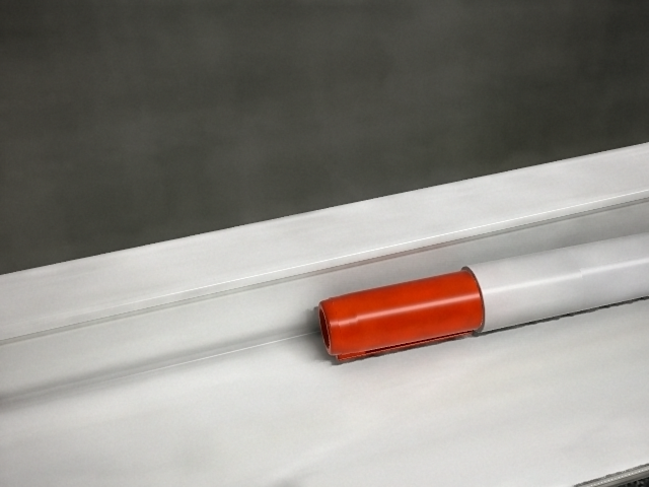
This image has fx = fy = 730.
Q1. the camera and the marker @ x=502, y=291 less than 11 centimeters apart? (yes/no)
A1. No.

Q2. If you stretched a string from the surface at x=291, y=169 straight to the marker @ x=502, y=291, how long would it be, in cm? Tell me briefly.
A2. The distance is about 36.0 centimeters.

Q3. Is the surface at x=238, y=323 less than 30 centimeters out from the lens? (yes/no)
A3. Yes.

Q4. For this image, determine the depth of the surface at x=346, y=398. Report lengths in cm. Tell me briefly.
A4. Roughly 19.6 centimeters from the viewpoint.

